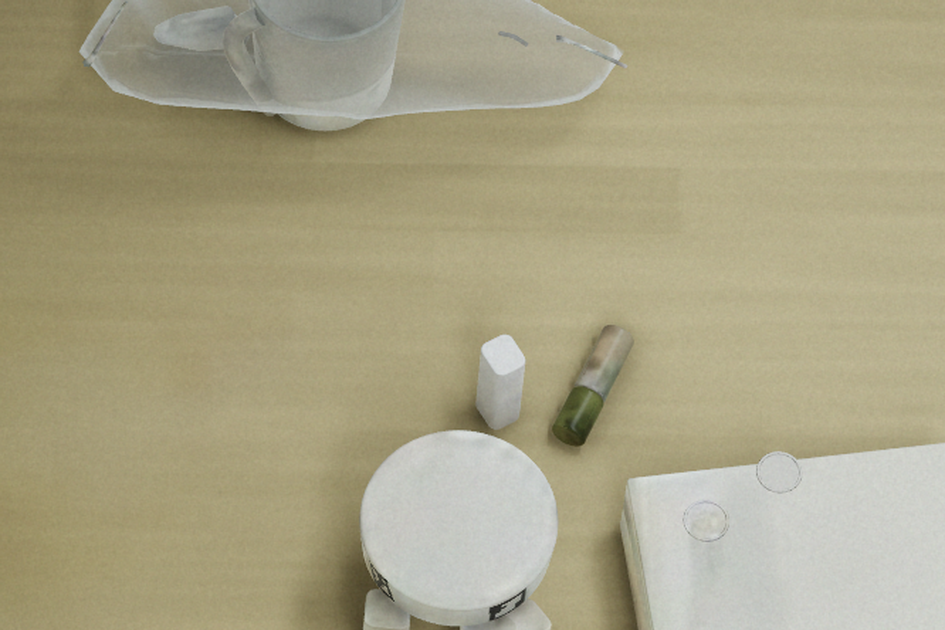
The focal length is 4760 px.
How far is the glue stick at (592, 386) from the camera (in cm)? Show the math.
Real span ≈ 7.3 cm
Edges: (564, 442), (622, 327)
Span in pixels = √((622 − 564)² + (442 − 327)²) = 129 px
Depth = focal length × real span ÷ span in pixels = 4760 × 7.3 ÷ 129 = 269.4 cm
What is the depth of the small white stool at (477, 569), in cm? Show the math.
Real span ≈ 9.2 cm
Edges: (366, 563), (544, 574)
Span in pixels = √((544 − 366)² + (574 − 563)²) = 178 px
Depth = focal length × real span ÷ span in pixels = 4760 × 9.2 ÷ 178 = 246.0 cm
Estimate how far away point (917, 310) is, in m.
2.657
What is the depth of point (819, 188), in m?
2.686
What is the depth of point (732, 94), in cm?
270.9
